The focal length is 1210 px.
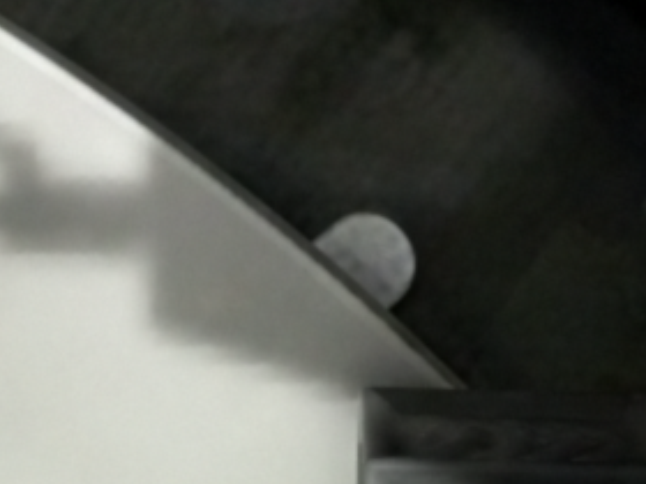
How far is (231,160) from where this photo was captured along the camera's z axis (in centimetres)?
96.3

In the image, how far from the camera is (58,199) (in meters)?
0.226

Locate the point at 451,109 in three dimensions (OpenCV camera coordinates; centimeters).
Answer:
(9.9, -10.2, 95.7)

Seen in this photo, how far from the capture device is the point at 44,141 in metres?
0.225

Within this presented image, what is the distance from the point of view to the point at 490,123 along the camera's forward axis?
0.957 m

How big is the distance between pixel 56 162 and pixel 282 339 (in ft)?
0.174

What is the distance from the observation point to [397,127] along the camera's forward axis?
3.146 feet

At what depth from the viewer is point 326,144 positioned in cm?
96.1

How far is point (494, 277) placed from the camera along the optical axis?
38.06 inches

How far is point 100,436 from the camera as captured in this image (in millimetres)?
230

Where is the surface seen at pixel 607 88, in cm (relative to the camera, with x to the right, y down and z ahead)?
(21.9, -11.7, 95.3)

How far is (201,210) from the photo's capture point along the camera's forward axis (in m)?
0.226

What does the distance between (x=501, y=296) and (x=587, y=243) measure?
0.078m

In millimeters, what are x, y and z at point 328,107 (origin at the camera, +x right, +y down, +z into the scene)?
(4, -104, 959)
